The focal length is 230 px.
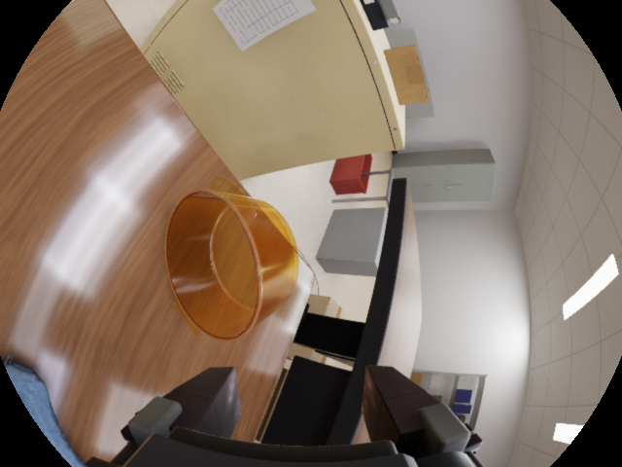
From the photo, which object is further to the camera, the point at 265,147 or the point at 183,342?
the point at 265,147

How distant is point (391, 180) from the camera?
1614mm

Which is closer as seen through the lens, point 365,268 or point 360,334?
point 360,334

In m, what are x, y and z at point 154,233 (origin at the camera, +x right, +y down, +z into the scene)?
(-0.102, 0.000, 0.125)

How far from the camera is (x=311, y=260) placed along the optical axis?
4.980 ft

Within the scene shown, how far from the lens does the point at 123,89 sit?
9.3 cm

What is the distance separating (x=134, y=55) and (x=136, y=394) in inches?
9.18

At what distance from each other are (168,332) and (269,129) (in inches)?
23.72

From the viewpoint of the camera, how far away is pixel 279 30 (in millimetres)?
357

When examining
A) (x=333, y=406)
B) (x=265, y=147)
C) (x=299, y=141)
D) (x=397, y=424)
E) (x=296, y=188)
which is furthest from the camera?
(x=296, y=188)

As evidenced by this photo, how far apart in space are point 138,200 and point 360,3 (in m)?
0.549

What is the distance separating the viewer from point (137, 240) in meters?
0.115

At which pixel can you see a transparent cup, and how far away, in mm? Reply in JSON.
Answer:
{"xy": [215, 270], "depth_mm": 163}

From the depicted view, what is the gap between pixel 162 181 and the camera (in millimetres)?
129

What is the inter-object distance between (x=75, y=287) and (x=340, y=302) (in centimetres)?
197.9

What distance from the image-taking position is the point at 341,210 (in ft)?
5.753

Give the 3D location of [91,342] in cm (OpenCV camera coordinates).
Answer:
(-13.0, 6.5, 8.0)

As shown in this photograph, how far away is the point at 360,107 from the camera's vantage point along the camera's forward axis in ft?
1.547
